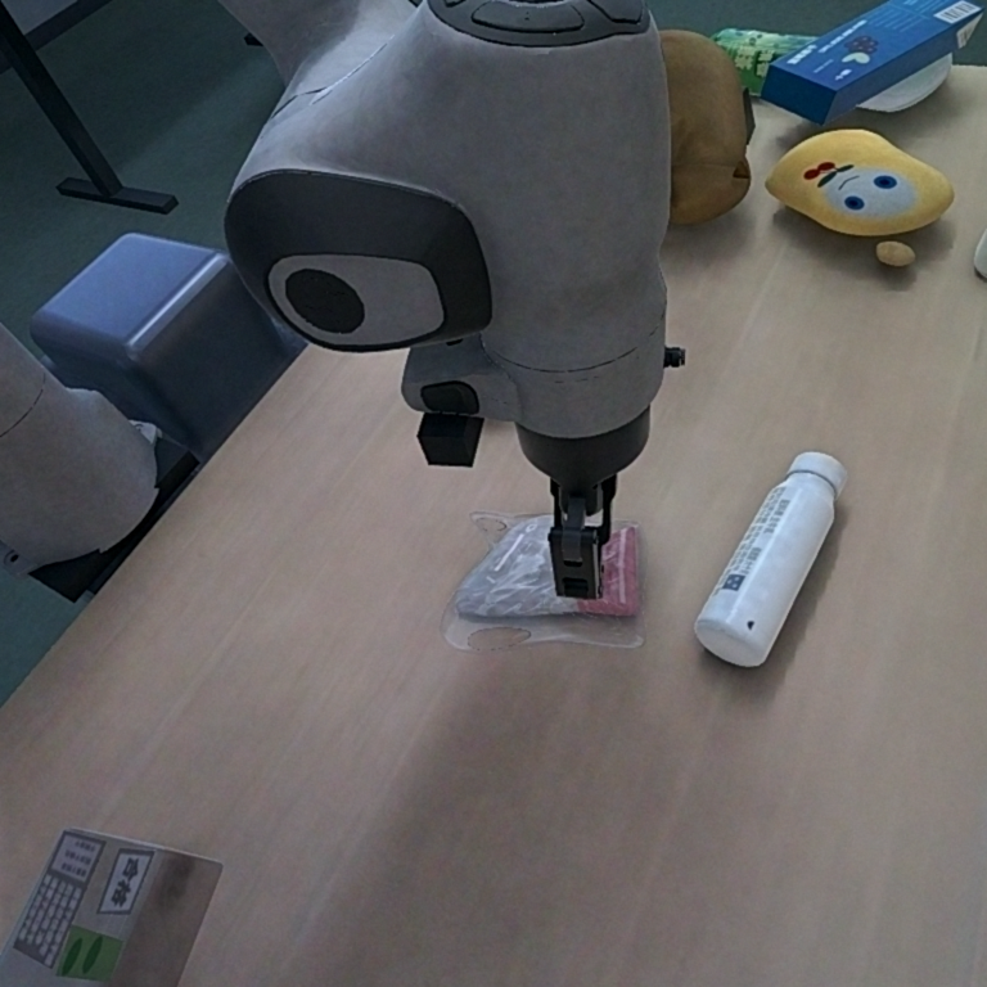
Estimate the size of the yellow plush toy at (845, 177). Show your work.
Real size ≈ 15.4 cm
Edge pixels: (793, 148), (929, 223)
Apparent size = √((929 − 793)² + (223 − 148)²) = 155 px
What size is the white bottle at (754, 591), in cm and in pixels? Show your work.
Real size ≈ 15.4 cm
Edge pixels: (722, 657), (813, 474)
Apparent size = √((813 − 722)² + (657 − 474)²) = 204 px
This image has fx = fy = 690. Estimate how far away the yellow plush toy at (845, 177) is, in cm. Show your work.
Depth = focal length × real size ÷ apparent size = 690 × 15.4 ÷ 155 = 68.6 cm
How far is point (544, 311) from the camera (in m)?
0.277
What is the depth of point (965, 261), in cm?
66.6
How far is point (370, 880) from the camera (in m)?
0.450
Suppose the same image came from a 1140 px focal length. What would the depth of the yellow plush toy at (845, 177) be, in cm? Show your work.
Depth = focal length × real size ÷ apparent size = 1140 × 15.4 ÷ 155 = 113.3 cm
